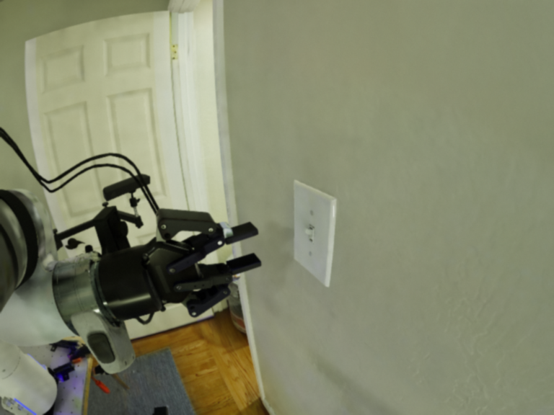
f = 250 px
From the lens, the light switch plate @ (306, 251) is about 33.4 cm away.
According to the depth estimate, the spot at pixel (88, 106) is 89.8 cm from the camera.
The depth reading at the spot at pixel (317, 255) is 31.3 cm.
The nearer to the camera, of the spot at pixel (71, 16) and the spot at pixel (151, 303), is the spot at pixel (151, 303).
